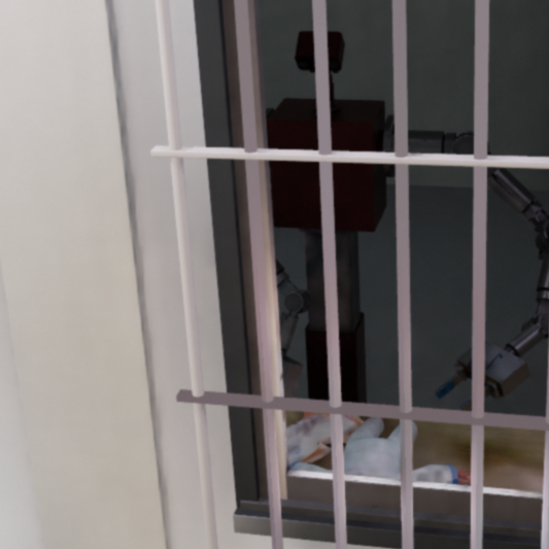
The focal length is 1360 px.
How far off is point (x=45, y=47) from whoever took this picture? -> Around 2.29 m.
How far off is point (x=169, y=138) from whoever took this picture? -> Around 2.08 m.
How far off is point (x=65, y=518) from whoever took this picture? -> Around 2.72 m.
